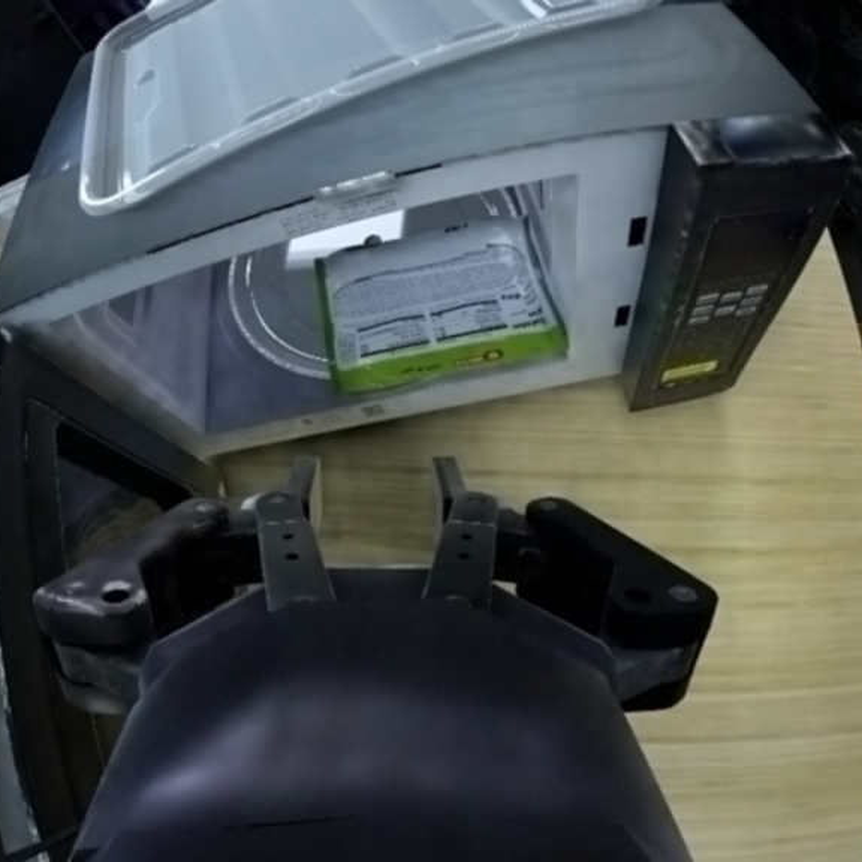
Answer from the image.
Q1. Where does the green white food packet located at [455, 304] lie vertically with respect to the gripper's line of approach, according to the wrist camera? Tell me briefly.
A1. Looks like 0.046 m up.

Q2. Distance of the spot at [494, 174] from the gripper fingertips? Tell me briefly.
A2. roughly 0.137 m

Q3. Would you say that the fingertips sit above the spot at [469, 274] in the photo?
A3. No.

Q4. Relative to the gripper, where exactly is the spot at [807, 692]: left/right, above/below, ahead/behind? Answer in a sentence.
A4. Shift 0.300 m to the right, 0.185 m down and 0.052 m forward.

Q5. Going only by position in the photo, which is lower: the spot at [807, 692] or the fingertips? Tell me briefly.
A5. The spot at [807, 692] is lower in the photo.

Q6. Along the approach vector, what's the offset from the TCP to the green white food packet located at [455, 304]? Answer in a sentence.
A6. The green white food packet located at [455, 304] is 0.203 m ahead.

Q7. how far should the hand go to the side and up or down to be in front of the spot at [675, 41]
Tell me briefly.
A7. 0.144 m to the right and 0.192 m up.

